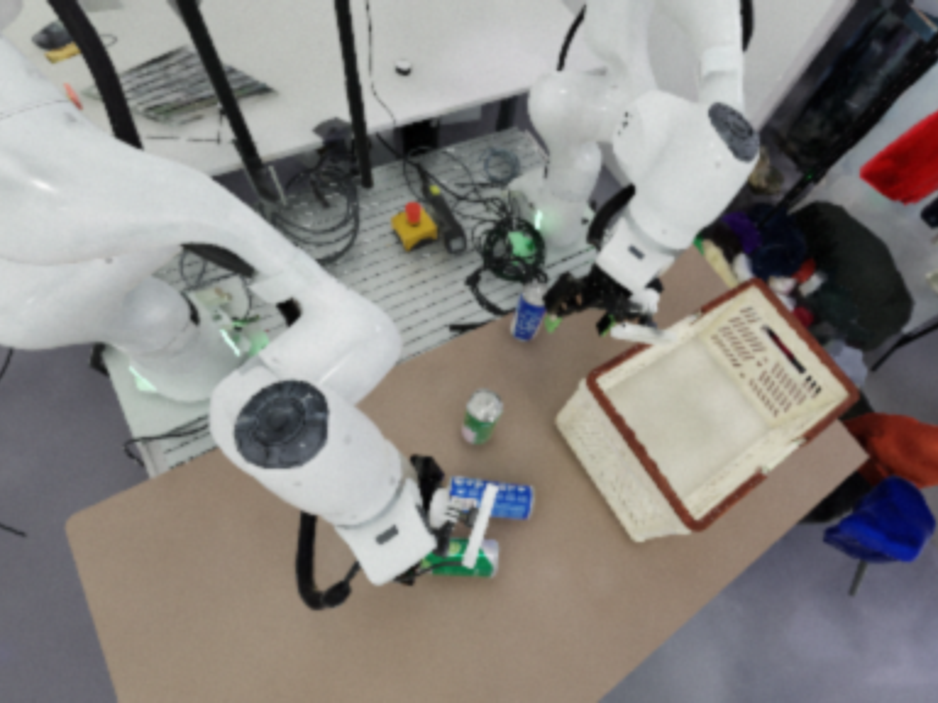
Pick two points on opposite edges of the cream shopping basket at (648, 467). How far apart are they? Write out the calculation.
Actual size ≈ 43.0 cm
Opposite edges: (601, 490), (800, 323)
Size in the image = √((800 − 601)² + (490 − 323)²) = 260 px
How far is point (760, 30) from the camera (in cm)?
155.2
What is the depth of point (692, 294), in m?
1.055
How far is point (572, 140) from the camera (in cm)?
91.7
